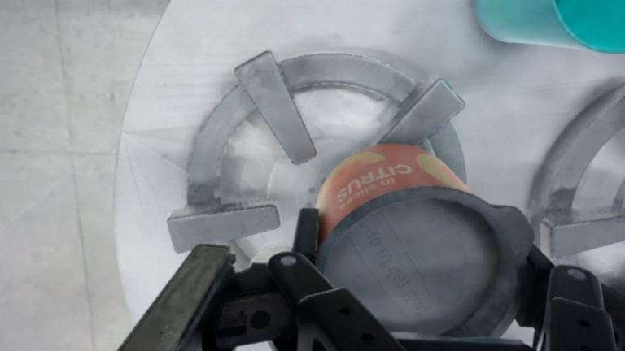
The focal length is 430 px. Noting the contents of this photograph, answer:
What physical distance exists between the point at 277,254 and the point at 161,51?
0.118 meters

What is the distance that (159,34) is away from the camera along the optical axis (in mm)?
189

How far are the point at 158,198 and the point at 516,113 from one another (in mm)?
176

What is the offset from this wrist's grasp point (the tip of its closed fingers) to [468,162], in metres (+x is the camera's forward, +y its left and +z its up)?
(0.042, -0.043, 0.027)

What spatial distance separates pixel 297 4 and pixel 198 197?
97 mm

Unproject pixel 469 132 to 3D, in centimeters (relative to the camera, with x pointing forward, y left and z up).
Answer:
(20.8, -7.6, 2.0)

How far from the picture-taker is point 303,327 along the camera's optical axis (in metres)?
0.099

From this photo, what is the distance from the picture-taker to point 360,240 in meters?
0.140

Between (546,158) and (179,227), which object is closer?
(179,227)

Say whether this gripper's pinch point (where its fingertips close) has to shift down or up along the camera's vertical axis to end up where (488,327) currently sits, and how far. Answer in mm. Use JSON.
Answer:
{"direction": "down", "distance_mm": 28}

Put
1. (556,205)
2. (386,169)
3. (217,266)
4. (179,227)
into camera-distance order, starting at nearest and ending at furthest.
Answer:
1. (217,266)
2. (386,169)
3. (179,227)
4. (556,205)

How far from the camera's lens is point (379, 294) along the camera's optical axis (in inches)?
5.75

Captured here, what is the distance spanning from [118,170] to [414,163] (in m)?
0.138

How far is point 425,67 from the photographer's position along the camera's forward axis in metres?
0.198

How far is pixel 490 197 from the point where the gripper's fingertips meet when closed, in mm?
74

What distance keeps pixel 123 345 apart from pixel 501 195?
19.0 cm

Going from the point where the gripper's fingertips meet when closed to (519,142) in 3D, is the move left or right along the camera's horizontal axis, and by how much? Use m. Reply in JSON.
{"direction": "right", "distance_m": 0.067}

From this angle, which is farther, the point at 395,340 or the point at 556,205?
the point at 556,205

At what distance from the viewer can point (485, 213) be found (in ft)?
0.407

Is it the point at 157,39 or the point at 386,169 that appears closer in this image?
the point at 386,169

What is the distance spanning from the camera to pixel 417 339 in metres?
0.096

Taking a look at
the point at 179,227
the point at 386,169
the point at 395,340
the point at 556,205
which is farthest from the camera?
the point at 556,205

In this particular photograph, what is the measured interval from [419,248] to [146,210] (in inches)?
5.30

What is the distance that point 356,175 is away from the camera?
0.498ft

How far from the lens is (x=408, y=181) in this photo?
131 millimetres

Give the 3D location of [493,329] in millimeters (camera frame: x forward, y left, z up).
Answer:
(137, -57, -49)

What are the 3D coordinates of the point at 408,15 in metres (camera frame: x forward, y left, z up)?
(0.192, -0.042, 0.071)
